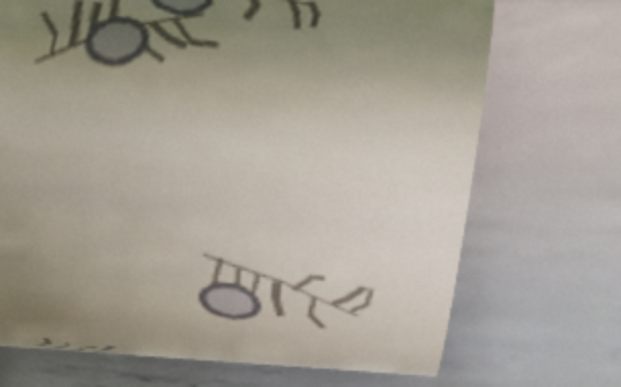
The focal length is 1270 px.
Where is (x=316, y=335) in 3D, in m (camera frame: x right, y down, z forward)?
(0.001, 0.018, 0.164)

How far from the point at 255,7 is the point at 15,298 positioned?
0.160ft

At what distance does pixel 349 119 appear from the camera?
0.507 ft

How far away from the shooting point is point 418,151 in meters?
0.154

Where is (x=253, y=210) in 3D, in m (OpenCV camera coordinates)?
(-0.007, 0.002, 0.155)

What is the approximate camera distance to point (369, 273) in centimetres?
15.7

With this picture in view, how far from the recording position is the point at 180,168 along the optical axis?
154mm

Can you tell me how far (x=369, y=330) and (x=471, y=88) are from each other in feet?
0.108

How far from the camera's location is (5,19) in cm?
15.6

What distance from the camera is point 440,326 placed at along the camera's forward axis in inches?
6.34

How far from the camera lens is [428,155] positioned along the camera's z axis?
154 millimetres

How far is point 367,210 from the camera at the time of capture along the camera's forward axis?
0.154m

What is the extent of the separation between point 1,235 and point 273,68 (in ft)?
0.131

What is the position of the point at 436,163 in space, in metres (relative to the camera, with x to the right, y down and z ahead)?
(0.015, -0.004, 0.154)

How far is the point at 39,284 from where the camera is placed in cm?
16.1

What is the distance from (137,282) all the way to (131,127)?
20 mm

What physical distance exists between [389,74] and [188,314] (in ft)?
0.131

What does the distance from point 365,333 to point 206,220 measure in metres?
0.026
